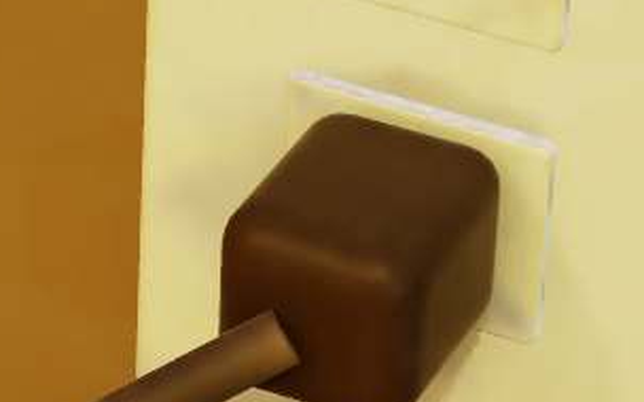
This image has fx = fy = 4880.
does the camera sit more than 1.3 metres from pixel [73, 371]
No
What's the straight distance from pixel [265, 265] over to pixel [443, 240]? Roughly is fine.
0.02 metres
how far pixel [73, 371] from pixel [611, 398]
Roughly is fine.
0.08 metres
What's the camera's distance to pixel [558, 13]? Roughly is fine.
0.54 metres
Taking depth into account, what's the distance between pixel [187, 140] and pixel [365, 373]? Roughly is fine.
0.05 metres
i need the depth for pixel [187, 140]
Roughly is fine.
0.57 metres
How far off is pixel [265, 265] from whoever took this picture? Roughly is fine.
0.53 metres
Need depth of pixel [611, 398] from the camera. Roughly is fine.
0.56 metres
